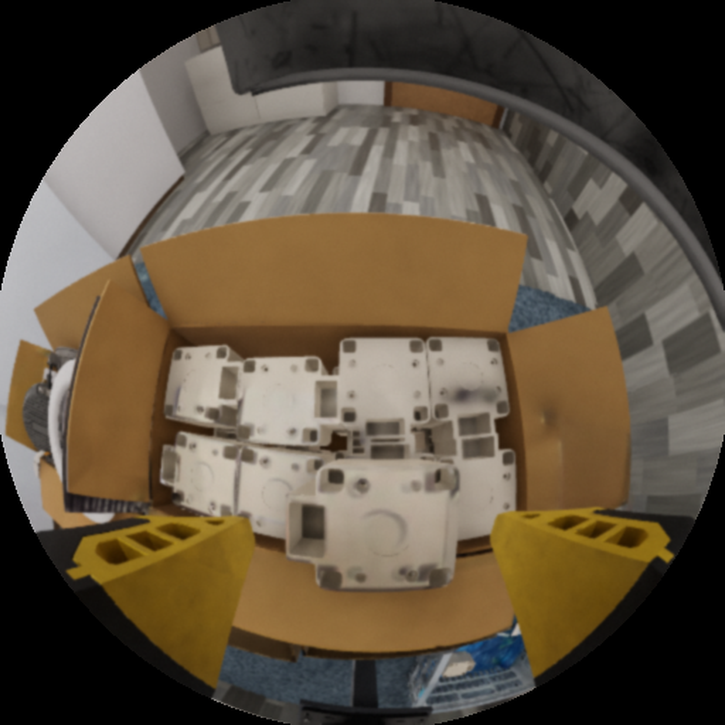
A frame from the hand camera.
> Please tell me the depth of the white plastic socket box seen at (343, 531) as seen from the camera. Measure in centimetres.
8.9
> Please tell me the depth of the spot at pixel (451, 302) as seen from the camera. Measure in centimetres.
15.7
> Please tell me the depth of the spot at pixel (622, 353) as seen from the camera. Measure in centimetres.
51.1
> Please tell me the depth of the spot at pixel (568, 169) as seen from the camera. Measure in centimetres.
66.0
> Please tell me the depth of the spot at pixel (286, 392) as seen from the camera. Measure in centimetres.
16.8
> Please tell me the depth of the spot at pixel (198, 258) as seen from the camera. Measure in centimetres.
13.7
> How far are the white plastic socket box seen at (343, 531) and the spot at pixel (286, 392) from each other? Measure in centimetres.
10.3
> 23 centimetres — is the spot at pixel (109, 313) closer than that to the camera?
Yes.
